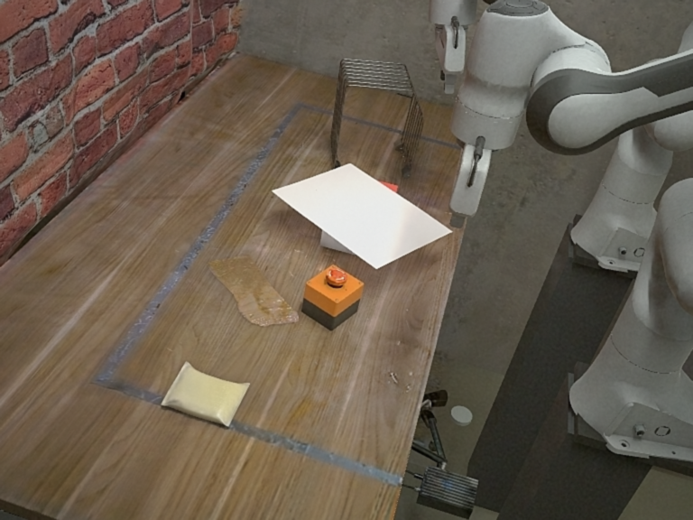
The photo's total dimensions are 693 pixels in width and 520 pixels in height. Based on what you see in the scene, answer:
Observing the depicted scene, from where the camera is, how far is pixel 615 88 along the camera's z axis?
0.816 m

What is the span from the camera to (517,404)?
1840mm

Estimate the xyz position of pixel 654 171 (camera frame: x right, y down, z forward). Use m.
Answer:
(0.595, -0.172, 1.448)

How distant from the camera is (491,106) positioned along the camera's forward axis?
36.72 inches

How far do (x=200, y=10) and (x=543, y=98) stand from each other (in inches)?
50.84

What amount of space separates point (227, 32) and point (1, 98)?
98.1 cm

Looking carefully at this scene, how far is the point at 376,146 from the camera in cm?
181.5

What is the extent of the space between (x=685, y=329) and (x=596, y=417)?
20.4 centimetres

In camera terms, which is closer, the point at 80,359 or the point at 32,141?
the point at 80,359

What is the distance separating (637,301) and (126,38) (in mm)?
1060

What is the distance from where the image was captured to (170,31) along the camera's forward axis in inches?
63.53

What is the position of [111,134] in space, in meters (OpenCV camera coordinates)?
(-0.481, -0.255, 1.534)

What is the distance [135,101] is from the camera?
5.253ft

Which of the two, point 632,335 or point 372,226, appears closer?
point 632,335

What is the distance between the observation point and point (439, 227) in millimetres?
1426

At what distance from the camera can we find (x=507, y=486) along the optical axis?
2.010 metres

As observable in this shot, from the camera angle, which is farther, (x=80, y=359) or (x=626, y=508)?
(x=626, y=508)
